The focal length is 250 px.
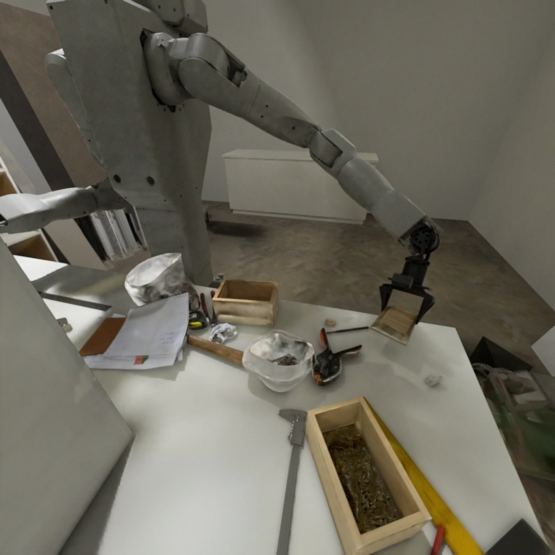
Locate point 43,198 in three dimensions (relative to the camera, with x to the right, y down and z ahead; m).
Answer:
(-0.799, -0.271, 0.860)

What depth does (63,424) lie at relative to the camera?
0.361 metres

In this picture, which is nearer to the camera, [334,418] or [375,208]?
[334,418]

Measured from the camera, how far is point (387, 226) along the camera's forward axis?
68.9 centimetres

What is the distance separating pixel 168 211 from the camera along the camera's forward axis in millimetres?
865

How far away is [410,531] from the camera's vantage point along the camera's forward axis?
0.351 metres

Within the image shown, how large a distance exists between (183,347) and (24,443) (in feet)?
1.178

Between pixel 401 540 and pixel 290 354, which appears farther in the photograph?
pixel 290 354

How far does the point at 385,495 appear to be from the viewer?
41.0 cm

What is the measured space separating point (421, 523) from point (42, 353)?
547mm

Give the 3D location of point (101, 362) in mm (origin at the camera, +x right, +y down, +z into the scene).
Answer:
(-457, 220, 654)

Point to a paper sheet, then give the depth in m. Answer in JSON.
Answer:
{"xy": [128, 364], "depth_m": 0.641}

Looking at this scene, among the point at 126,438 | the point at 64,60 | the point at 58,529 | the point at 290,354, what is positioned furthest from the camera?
the point at 64,60

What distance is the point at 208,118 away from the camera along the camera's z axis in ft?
3.113

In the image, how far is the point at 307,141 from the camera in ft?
2.724

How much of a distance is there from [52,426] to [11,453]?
4.6 centimetres

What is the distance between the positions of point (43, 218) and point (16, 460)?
841 millimetres

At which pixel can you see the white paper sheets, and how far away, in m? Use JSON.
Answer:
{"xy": [144, 324], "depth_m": 0.728}

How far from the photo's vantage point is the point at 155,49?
626 mm
